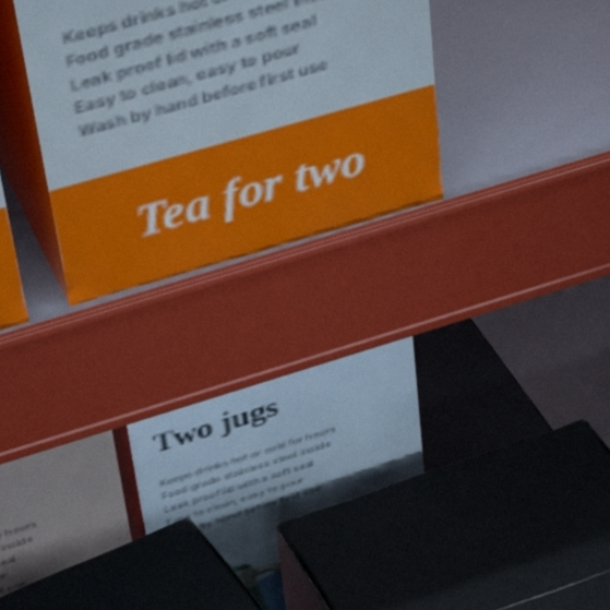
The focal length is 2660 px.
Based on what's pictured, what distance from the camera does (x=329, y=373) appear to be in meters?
1.167

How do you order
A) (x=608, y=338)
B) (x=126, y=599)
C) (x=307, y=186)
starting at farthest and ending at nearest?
(x=608, y=338) → (x=126, y=599) → (x=307, y=186)

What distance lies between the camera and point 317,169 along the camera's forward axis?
35.73 inches

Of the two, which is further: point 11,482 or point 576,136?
point 11,482

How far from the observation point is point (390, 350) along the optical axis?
1173 millimetres

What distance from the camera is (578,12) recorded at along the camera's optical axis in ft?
3.354

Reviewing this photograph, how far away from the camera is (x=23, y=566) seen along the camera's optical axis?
1165 millimetres

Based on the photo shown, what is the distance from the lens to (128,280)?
0.906 metres

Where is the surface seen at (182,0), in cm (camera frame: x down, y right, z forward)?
(-9.7, -3.9, 85.2)

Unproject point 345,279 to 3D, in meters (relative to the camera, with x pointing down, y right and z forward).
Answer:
(-0.008, 0.014, 0.898)

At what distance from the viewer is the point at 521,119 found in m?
0.968

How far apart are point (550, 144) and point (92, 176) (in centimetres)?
17.6

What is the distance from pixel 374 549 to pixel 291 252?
0.242m

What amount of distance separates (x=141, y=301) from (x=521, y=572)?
0.885 feet

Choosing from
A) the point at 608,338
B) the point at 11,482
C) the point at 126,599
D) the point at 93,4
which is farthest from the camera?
the point at 608,338

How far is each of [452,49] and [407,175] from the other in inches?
4.08

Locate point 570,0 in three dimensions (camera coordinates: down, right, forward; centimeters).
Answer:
(-11.7, 10.2, 103.0)

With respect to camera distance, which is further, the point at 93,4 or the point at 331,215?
the point at 331,215

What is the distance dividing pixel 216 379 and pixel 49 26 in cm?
13.8

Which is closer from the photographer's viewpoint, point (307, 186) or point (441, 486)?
point (307, 186)

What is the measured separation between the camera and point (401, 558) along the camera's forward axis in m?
1.086

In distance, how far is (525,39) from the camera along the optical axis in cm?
101.0

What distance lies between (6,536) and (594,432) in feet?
0.845
